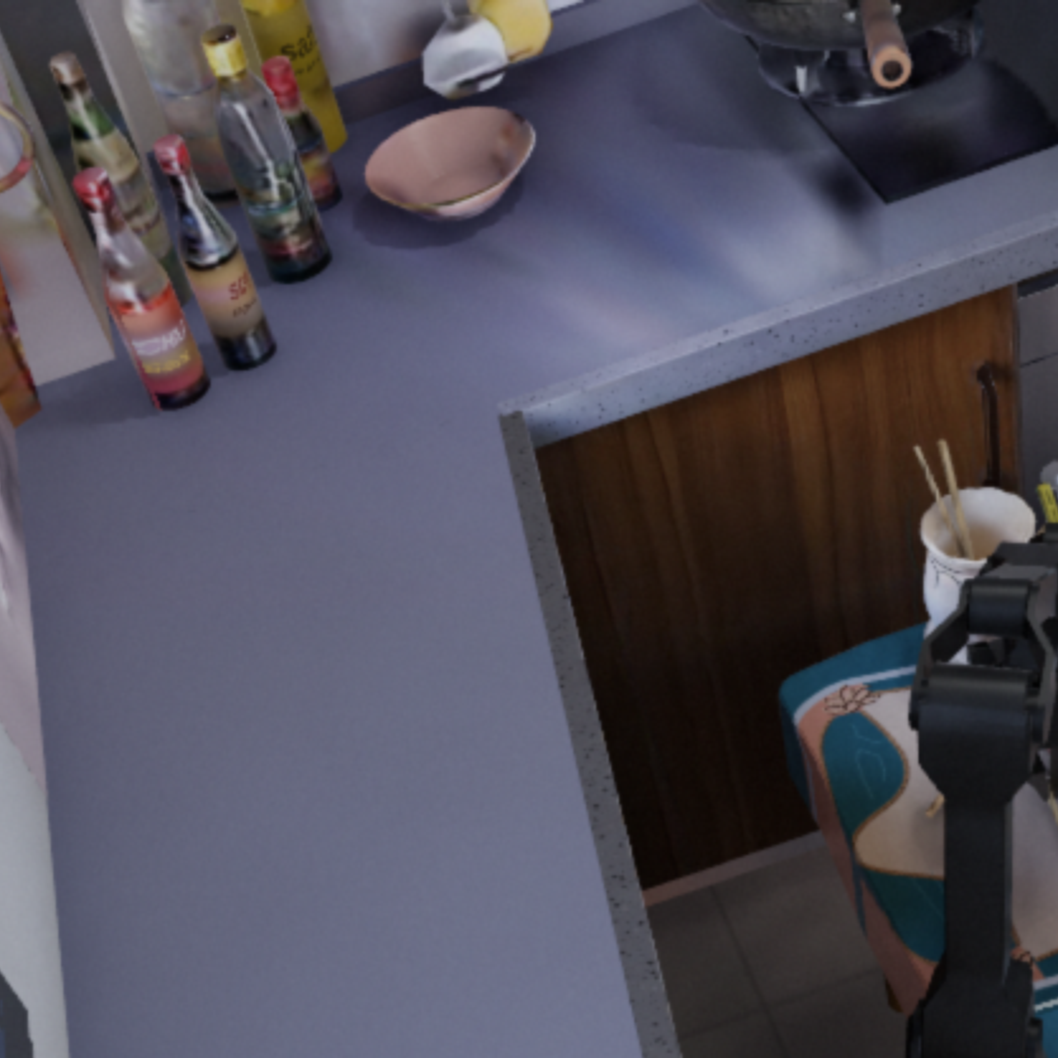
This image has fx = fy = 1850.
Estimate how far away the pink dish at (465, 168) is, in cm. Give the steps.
Real size ≈ 16.7 cm
Edges: (382, 200), (529, 126)
Apparent size = √((529 - 382)² + (200 - 126)²) = 165 px
Distance from the camera = focal length · real size / apparent size = 1850 · 16.7 / 165 = 187.2 cm
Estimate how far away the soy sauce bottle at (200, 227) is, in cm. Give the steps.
Real size ≈ 24.0 cm
Edges: (164, 137), (256, 367)
Apparent size = √((256 - 164)² + (367 - 137)²) = 248 px
Distance from the camera = focal length · real size / apparent size = 1850 · 24.0 / 248 = 179.0 cm
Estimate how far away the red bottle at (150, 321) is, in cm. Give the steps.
Real size ≈ 24.4 cm
Edges: (85, 170), (186, 405)
Apparent size = √((186 - 85)² + (405 - 170)²) = 256 px
Distance from the camera = focal length · real size / apparent size = 1850 · 24.4 / 256 = 176.3 cm
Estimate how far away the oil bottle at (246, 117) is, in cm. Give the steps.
Real size ≈ 26.4 cm
Edges: (213, 25), (306, 278)
Apparent size = √((306 - 213)² + (278 - 25)²) = 270 px
Distance from the camera = focal length · real size / apparent size = 1850 · 26.4 / 270 = 180.9 cm
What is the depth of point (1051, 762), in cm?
154.0
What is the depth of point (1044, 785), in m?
1.518
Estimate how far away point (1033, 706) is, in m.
1.151
